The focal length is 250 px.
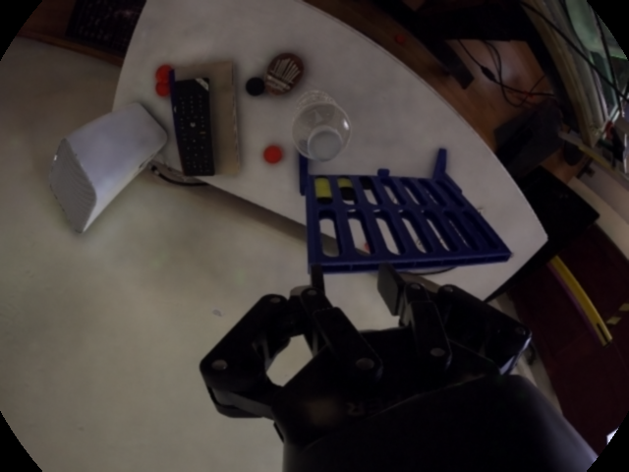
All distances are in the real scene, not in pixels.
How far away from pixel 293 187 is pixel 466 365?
0.420 m

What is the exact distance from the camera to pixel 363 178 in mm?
391

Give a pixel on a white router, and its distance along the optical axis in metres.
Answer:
(106, 163), 0.220 metres

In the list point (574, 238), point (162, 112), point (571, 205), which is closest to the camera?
point (162, 112)

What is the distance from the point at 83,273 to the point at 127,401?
0.168m

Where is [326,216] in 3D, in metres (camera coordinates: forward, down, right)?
(0.316, -0.025, 0.016)

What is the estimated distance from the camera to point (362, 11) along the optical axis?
652 mm

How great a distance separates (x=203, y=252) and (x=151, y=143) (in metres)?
0.197

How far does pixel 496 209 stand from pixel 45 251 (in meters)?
0.878

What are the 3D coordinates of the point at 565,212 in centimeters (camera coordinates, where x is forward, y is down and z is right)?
(77.2, -11.4, 124.4)

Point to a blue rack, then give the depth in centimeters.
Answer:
(481, 241), 26.3 centimeters

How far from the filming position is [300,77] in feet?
1.032

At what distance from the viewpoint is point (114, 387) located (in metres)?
0.165

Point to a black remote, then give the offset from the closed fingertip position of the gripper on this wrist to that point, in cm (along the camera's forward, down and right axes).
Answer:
(200, 145), offset (16.5, -16.8, -19.9)

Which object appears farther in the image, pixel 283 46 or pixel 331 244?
pixel 331 244

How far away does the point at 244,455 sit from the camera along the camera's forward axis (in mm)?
193

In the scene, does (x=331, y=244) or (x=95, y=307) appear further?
(x=331, y=244)

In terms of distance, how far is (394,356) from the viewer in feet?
0.260

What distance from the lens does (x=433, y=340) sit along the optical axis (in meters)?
0.076

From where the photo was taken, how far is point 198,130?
32.2 centimetres
